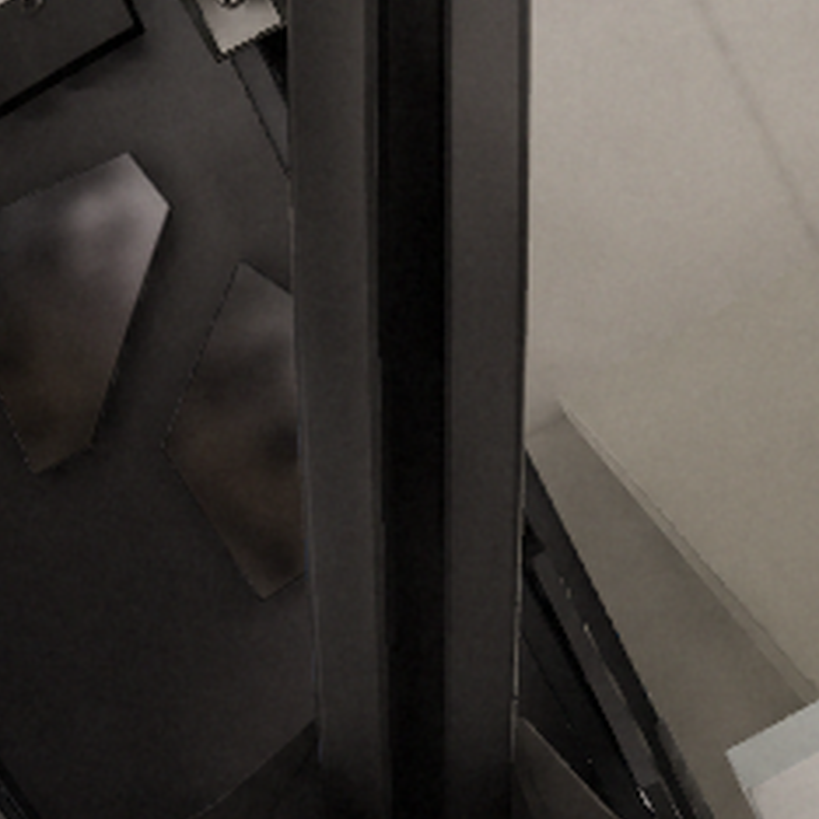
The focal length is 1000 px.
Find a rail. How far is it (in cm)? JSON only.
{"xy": [453, 145], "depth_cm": 7.9}
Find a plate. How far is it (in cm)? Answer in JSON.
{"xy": [50, 274], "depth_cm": 22.6}
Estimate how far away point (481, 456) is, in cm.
8.5
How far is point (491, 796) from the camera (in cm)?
9.4
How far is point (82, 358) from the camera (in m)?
0.228
